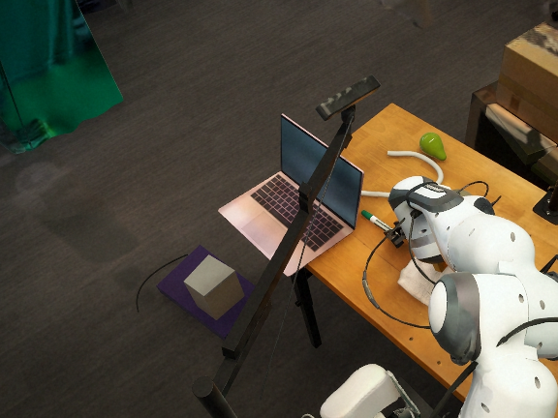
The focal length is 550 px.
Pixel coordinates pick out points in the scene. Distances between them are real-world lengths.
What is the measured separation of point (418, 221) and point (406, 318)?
12.40 inches

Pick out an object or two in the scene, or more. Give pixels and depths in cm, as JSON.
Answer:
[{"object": "green fruit", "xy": [427, 145], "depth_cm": 154.3}, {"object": "white rope", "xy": [394, 154], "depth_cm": 159.3}]

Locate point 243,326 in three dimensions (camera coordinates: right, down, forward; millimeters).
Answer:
(-62, 207, 980)

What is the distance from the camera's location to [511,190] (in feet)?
4.813

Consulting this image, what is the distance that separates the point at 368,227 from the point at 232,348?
2.061 feet

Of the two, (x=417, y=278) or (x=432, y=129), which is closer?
(x=417, y=278)

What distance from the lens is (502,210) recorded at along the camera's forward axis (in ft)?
4.698

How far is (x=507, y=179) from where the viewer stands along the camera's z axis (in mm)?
1491

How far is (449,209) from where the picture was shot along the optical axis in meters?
0.910

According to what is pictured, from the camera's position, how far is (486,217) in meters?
0.819

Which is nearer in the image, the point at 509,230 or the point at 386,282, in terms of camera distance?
the point at 509,230

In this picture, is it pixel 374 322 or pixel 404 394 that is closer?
pixel 404 394

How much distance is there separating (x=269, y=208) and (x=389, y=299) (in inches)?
16.71

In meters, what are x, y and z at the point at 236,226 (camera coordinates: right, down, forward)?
(-0.114, 0.049, 1.522)

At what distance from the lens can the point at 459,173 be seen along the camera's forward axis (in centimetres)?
152.8

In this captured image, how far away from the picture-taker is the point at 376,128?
1685 mm

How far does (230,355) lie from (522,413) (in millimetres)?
492

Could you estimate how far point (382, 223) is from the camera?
1444 mm
